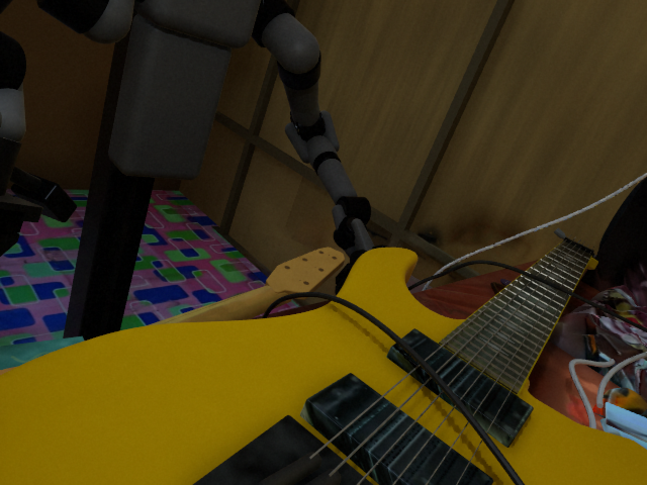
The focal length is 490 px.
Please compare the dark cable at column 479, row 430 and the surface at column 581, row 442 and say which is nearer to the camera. I'd say the dark cable at column 479, row 430.
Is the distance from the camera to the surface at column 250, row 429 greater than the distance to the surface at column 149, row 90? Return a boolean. false
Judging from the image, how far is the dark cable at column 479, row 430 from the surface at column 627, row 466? ~11.4 centimetres
